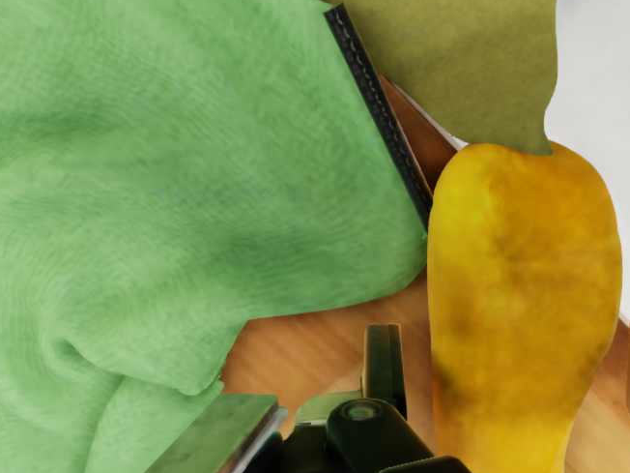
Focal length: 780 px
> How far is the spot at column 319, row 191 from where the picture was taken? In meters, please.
Roughly 0.156 meters.
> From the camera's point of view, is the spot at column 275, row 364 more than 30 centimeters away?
No
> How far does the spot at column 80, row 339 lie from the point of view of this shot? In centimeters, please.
Depth: 17.1 centimeters.
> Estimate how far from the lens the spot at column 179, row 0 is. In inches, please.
Approximately 5.8 inches.
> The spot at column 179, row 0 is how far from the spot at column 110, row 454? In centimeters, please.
The distance is about 10.4 centimeters.
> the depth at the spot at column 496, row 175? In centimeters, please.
I'd estimate 13.3 centimeters.
